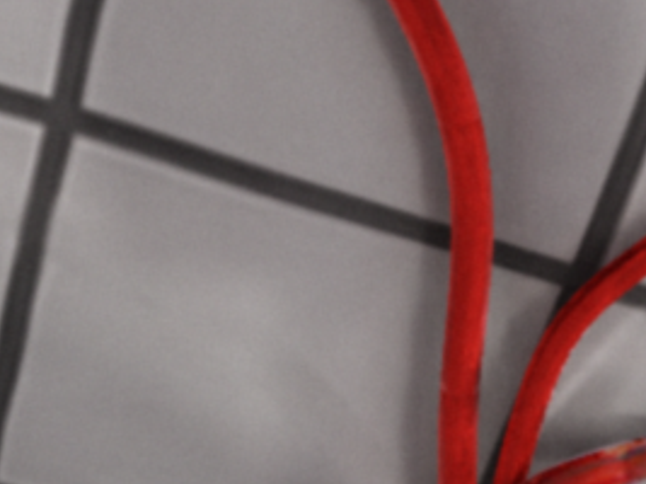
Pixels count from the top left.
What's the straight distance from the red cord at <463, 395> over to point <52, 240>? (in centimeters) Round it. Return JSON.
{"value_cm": 4}
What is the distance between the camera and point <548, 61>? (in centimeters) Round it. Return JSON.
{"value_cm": 11}
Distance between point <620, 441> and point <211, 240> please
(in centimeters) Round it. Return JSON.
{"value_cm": 4}
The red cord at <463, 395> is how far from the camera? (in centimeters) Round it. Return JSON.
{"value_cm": 11}
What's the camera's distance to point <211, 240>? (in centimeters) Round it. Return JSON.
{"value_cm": 12}
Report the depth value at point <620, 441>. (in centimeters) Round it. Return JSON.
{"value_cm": 12}
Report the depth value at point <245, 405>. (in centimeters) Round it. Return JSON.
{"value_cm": 12}
